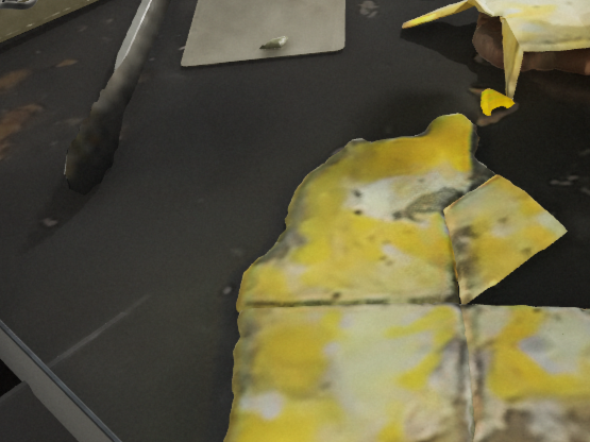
Checking: how far is the spot at (356, 354) from my camera right now? Round it. 40 cm.
How much is the distance from the spot at (94, 332) to the spot at (356, 354)? Round it. Close to 13 cm.
the spot at (574, 9) further from lens than the spot at (413, 285) Yes
Along the viewing direction, how far away is the spot at (94, 332)? Round it. That's 44 cm.
Find the real distance, not the image one, between the spot at (413, 285) and the spot at (574, 9). Round it. They're about 22 cm apart.
Need depth of the spot at (285, 424) from the camera. Round it. Around 38 cm.
Distance between the spot at (285, 424) and the spot at (419, 312) please
Round it. It comes to 8 cm.
